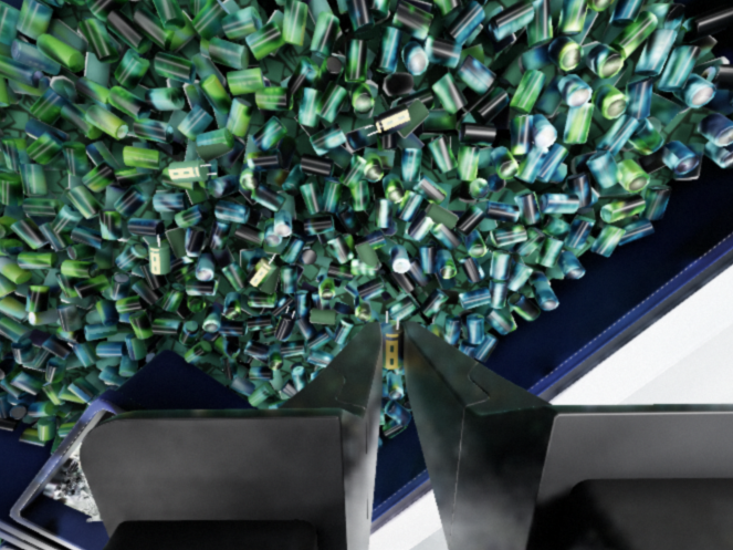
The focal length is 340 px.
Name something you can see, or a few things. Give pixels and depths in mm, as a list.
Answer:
- metal rail (608, 381): 142 mm

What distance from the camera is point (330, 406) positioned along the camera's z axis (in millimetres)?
58

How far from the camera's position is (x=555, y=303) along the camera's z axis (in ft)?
0.508

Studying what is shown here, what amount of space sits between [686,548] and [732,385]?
27.4 centimetres

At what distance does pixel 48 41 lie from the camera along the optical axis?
0.132 metres

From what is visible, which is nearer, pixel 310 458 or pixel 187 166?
pixel 310 458

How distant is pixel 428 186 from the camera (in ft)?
0.481

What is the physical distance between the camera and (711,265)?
0.432ft

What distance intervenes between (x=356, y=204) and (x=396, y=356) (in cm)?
7.4

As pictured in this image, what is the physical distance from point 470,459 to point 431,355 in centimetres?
2.6

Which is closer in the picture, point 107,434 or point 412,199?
point 107,434

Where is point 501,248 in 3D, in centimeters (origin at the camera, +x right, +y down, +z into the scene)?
(6.3, -1.2, 16.3)

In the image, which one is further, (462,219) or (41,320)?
(41,320)

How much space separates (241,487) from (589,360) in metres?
0.150

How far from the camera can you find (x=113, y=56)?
0.137m

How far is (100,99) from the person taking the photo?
13.8 centimetres

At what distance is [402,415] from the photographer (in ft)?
0.601

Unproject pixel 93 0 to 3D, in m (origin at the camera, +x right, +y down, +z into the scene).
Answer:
(-0.101, -0.102, 0.126)
